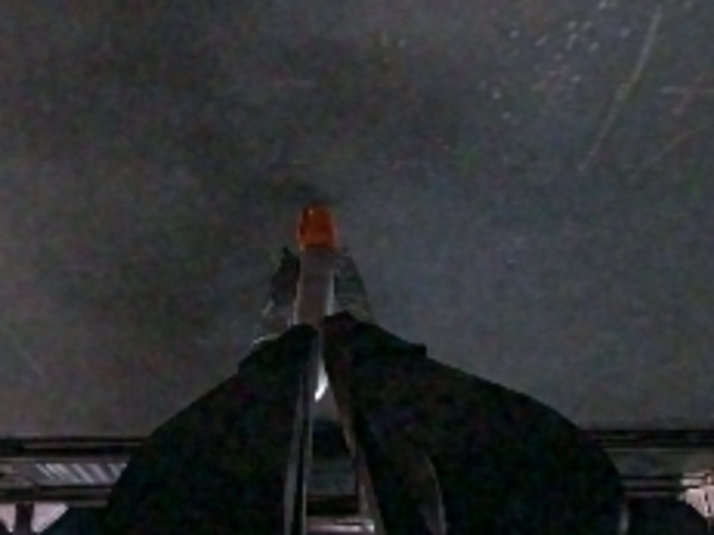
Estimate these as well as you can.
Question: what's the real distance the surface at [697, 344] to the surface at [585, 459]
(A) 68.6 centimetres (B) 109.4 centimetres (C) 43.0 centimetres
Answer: C

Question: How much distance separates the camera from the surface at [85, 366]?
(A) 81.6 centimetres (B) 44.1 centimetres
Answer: B

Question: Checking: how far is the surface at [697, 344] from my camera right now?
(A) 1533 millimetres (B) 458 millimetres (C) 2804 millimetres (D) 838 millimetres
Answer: B

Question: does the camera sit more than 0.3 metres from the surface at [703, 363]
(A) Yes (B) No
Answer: A

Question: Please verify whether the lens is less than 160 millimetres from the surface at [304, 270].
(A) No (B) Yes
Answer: A

